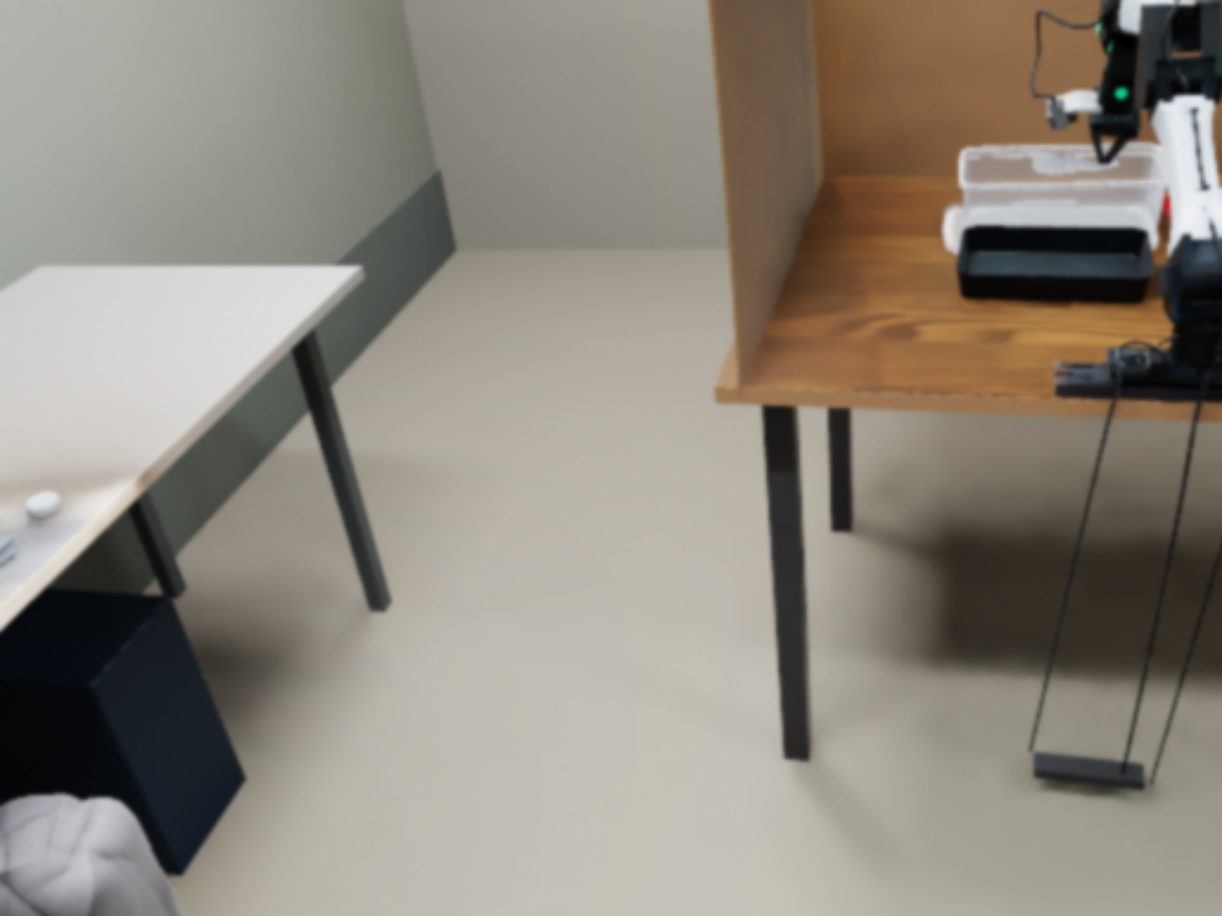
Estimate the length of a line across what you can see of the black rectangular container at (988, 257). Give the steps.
Physical size ≈ 27.4 cm
Edge pixels: (956, 264), (1152, 264)
Size in the image = 1152 − 956 = 196 px
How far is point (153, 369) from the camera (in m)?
1.799
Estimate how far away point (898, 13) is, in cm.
201.7
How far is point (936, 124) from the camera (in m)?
2.100
